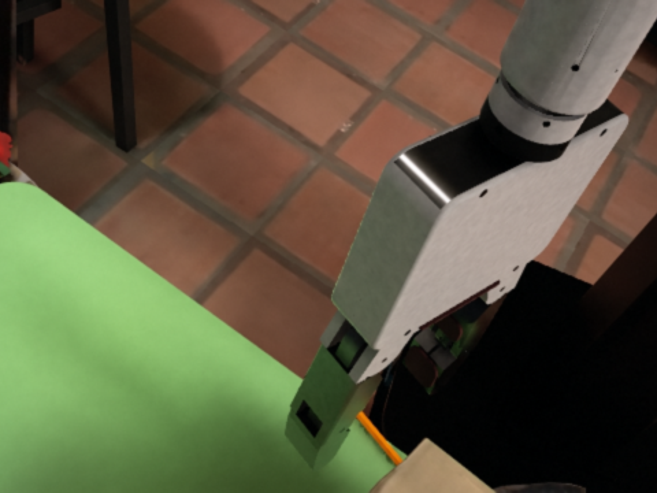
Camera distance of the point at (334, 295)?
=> 0.51 metres
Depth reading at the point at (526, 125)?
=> 0.43 metres
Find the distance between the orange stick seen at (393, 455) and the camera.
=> 0.76 metres
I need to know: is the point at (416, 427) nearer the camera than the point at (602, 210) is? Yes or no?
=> yes
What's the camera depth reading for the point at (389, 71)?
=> 2.13 metres
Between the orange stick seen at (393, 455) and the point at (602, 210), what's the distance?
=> 1.43 metres
